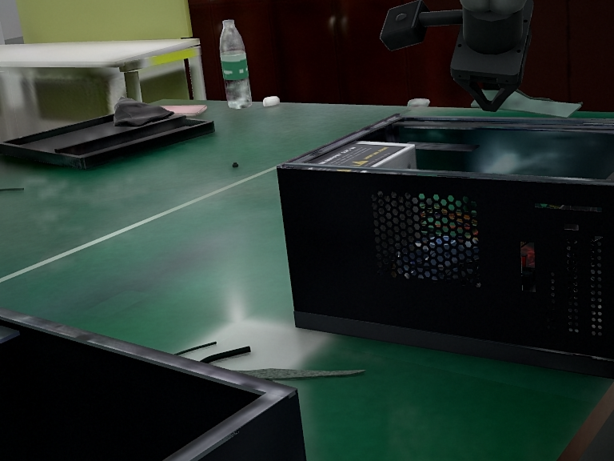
<question>depth from camera for the black curved rod near [225, 354]</question>
<answer>approx. 948 mm</answer>
<question>depth from camera for the grey-green flat strip near [551, 106]</question>
<answer>approx. 958 mm</answer>
<question>depth from camera for the water bottle near [240, 98]</question>
<answer>approx. 2264 mm</answer>
